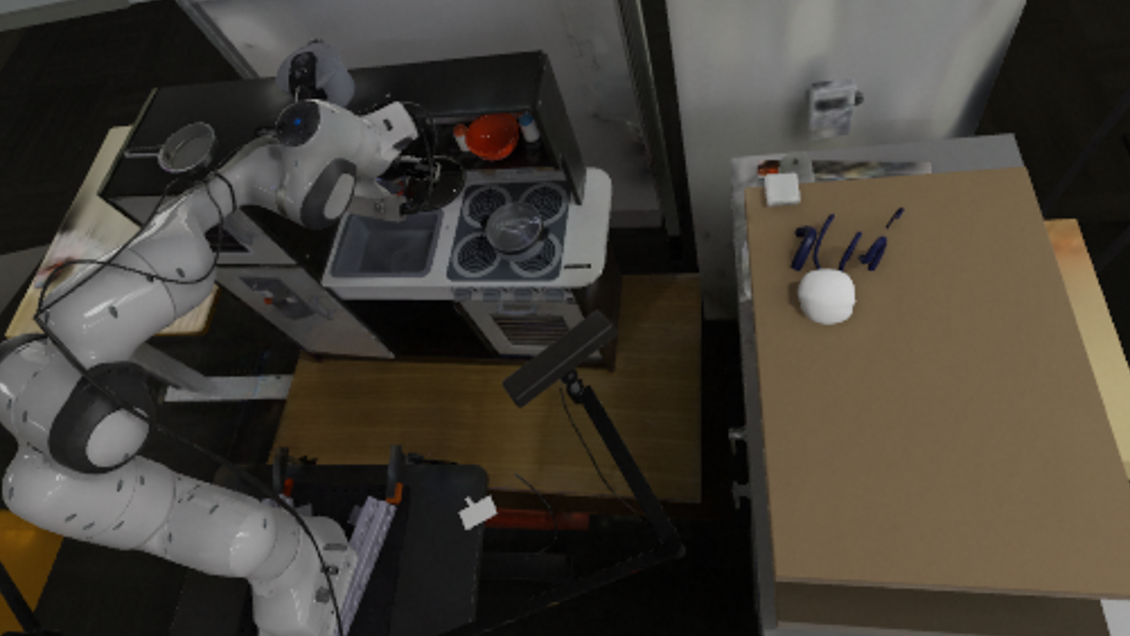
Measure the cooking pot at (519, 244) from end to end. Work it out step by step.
Actual size ≈ 12.4 cm
Opposite edges: (491, 245), (540, 217)
Size in pixels = √((540 - 491)² + (245 - 217)²) = 56 px
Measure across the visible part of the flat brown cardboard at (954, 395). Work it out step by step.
Actual size ≈ 47.0 cm
Opposite edges: (936, 173), (970, 592)
Size in pixels = √((970 - 936)² + (592 - 173)²) = 420 px
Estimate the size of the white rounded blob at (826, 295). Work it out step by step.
Actual size ≈ 6.4 cm
Opposite edges: (826, 268), (826, 324)
Size in pixels = 324 - 268 = 56 px
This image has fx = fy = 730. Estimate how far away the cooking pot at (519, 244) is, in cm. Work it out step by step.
Depth = focal length · actual size / size in pixels = 730 · 12.4 / 56 = 161.6 cm
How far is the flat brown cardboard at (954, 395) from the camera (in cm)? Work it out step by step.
Depth = focal length · actual size / size in pixels = 730 · 47.0 / 420 = 81.7 cm
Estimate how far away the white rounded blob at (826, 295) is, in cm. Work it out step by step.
Depth = focal length · actual size / size in pixels = 730 · 6.4 / 56 = 83.4 cm
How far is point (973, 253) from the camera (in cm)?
83.8
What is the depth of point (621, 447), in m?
1.04
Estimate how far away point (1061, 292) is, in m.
0.79
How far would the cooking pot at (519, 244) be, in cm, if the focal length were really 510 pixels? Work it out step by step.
Depth = focal length · actual size / size in pixels = 510 · 12.4 / 56 = 112.9 cm
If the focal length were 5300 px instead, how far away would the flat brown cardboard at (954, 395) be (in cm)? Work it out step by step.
Depth = focal length · actual size / size in pixels = 5300 · 47.0 / 420 = 593.1 cm
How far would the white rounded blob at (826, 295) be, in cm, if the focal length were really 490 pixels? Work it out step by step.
Depth = focal length · actual size / size in pixels = 490 · 6.4 / 56 = 56.0 cm
